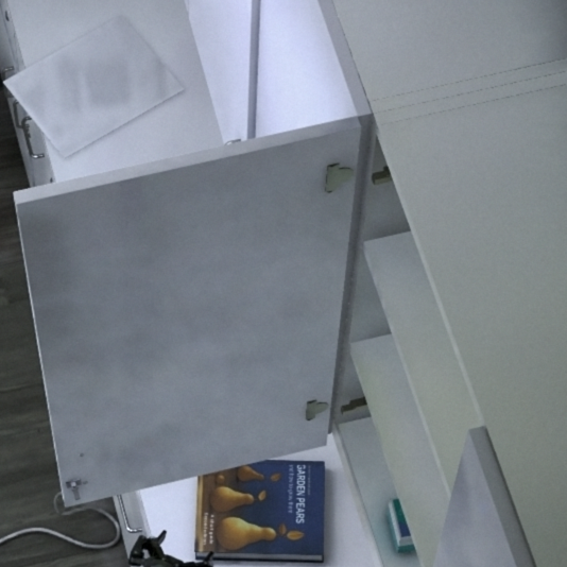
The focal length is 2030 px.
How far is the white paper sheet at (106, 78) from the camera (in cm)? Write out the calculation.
Physical size ~ 29.7 cm
Opposite edges: (34, 120), (152, 52)
Apparent size = sqrt((152 - 34)**2 + (120 - 52)**2) = 136 px
Distance from the camera = focal length * physical size / apparent size = 2030 * 29.7 / 136 = 443.3 cm
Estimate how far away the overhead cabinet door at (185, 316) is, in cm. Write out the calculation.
Physical size ~ 44.1 cm
Opposite edges: (38, 349), (343, 282)
Apparent size = sqrt((343 - 38)**2 + (349 - 282)**2) = 312 px
Distance from the camera = focal length * physical size / apparent size = 2030 * 44.1 / 312 = 286.9 cm
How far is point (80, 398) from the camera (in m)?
2.980
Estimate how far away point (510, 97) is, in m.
2.547
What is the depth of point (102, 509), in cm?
477.0
